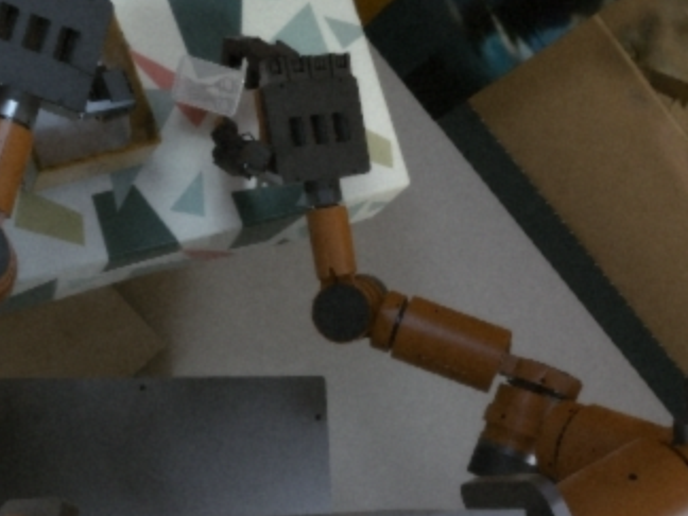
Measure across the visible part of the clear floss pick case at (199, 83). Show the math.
Real size ≈ 8.2 cm
Edge pixels: (176, 76), (239, 95)
Size in the image = √((239 - 176)² + (95 - 76)²) = 66 px
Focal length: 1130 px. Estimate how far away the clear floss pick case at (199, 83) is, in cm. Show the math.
Distance from the camera = focal length · real size / size in the image = 1130 · 8.2 / 66 = 140.4 cm
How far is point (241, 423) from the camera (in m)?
1.570
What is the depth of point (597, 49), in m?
1.893
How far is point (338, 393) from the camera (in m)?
2.064
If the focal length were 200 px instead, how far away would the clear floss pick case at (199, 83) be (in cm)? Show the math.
Distance from the camera = focal length · real size / size in the image = 200 · 8.2 / 66 = 24.8 cm
